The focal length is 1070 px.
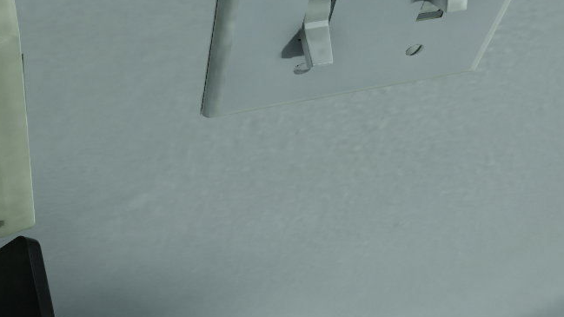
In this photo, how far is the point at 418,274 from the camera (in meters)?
0.654

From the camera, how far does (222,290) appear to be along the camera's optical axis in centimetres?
58.3

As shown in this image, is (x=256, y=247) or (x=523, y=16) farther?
(x=256, y=247)

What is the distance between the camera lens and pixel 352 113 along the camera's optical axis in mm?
449

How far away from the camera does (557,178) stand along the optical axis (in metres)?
0.582

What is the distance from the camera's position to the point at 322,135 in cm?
45.9

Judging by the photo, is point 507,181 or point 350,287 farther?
point 350,287

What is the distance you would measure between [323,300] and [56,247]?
215 mm

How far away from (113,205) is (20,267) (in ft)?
0.405

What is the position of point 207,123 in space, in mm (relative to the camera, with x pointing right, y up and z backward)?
(-30, 14, -421)

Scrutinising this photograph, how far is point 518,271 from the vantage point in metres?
0.708

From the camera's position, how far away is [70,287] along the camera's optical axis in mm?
520

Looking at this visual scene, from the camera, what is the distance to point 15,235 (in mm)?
455

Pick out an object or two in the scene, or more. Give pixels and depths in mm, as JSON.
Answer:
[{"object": "light switch toggle", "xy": [314, 49], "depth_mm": 373}]

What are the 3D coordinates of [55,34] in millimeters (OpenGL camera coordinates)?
(-74, 40, -343)

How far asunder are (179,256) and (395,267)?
0.524 feet

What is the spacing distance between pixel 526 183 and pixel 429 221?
0.178 feet

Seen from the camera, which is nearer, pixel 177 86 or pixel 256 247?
pixel 177 86
